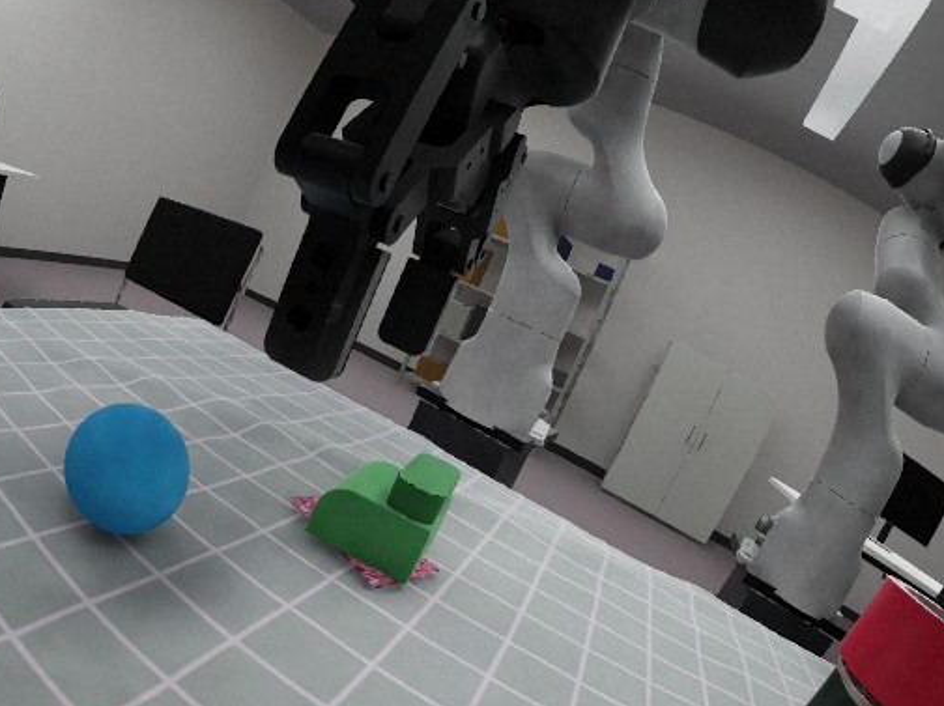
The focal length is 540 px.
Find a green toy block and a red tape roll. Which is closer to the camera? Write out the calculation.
Green toy block: pixel (365, 516), depth: about 28.1 cm
Red tape roll: pixel (900, 624), depth: about 14.7 cm
Compare the depths: 14.7 < 28.1
Closer: red tape roll
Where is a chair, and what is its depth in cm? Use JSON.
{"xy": [178, 266], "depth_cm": 139.7}
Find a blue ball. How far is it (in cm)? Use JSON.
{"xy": [141, 465], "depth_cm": 20.4}
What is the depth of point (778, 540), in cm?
53.6
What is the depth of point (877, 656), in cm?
15.2
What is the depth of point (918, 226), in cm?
46.5
